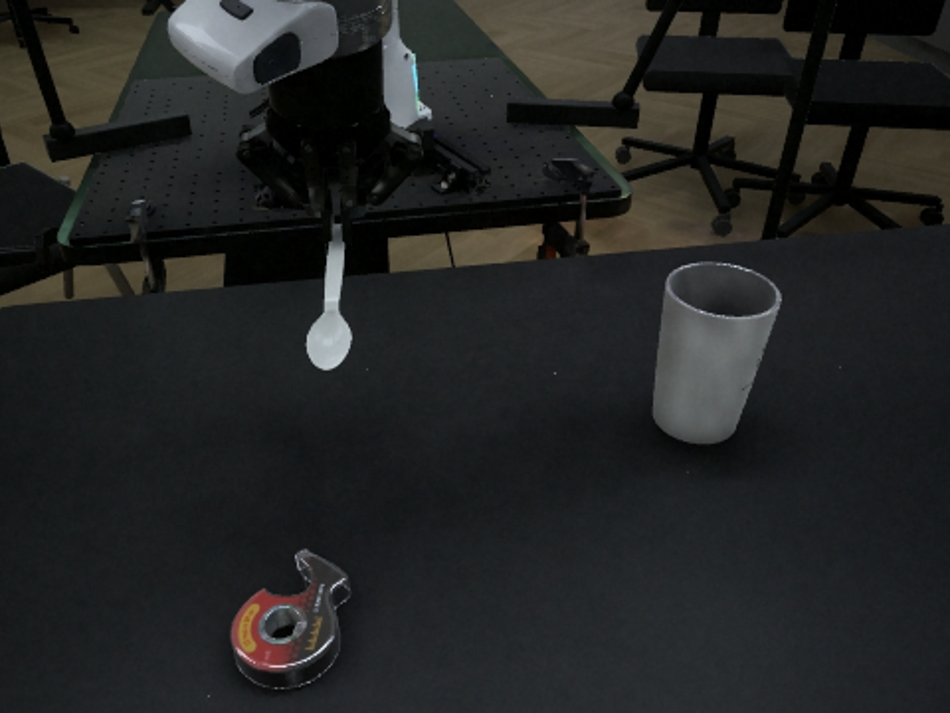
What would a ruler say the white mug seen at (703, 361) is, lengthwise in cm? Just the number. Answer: 14.6
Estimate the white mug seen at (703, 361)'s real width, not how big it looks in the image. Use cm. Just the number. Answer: 7.7
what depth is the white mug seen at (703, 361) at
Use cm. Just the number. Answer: 61.3
